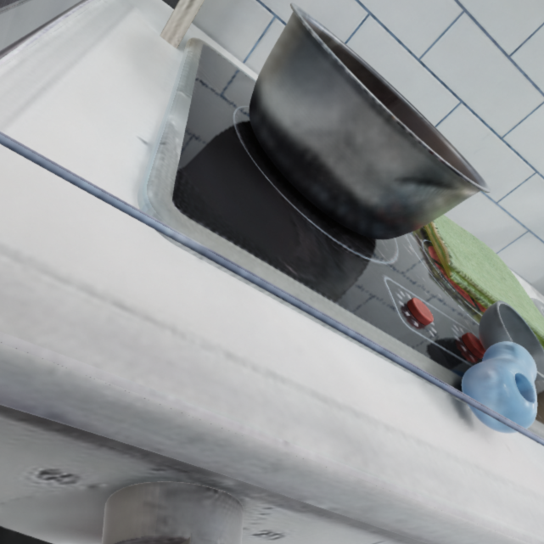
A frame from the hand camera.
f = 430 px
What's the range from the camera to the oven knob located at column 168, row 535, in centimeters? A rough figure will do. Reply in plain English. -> The range from the camera to the oven knob located at column 168, row 535 is 11 cm.
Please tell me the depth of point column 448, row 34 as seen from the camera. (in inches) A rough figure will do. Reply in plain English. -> The distance from the camera to point column 448, row 34 is 12 in.
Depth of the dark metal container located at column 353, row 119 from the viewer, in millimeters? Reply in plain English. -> Along the camera's viewing axis, the dark metal container located at column 353, row 119 is 154 mm out.
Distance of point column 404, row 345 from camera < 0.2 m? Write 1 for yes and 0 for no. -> 1
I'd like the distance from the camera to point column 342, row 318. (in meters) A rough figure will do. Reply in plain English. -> From the lens, point column 342, row 318 is about 0.14 m away.
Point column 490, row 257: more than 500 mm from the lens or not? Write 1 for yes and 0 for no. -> 0
